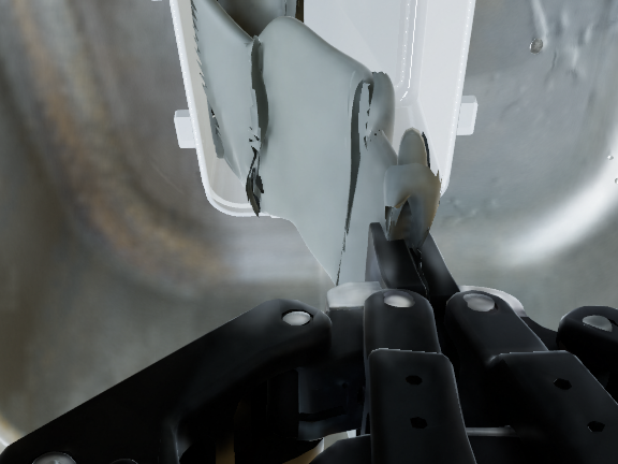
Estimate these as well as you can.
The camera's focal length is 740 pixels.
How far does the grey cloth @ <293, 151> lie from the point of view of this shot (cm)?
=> 30.3 cm.
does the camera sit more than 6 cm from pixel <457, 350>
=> Yes.
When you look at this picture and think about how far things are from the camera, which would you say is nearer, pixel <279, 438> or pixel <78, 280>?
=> Pixel <279, 438>.
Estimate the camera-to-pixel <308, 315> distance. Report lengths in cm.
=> 12.2 cm.
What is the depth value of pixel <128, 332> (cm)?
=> 45.5 cm.
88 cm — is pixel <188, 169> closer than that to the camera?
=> Yes.
